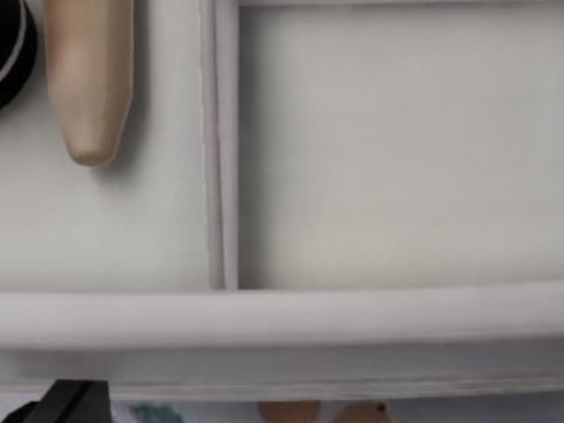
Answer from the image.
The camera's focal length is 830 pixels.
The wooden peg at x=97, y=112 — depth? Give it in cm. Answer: That's 12.0 centimetres.
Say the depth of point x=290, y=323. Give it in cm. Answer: Its depth is about 10.0 centimetres.
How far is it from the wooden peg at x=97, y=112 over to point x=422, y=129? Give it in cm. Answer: ~5.0 centimetres
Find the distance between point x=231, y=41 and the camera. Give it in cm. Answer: The camera is 12.0 centimetres from point x=231, y=41.
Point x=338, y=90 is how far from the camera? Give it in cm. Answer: 13.2 centimetres from the camera.
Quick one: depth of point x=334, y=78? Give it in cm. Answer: About 13.3 centimetres from the camera.
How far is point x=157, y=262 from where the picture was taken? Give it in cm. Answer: Roughly 12.7 centimetres.
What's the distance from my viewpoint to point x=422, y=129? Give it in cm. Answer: Around 13.0 centimetres.
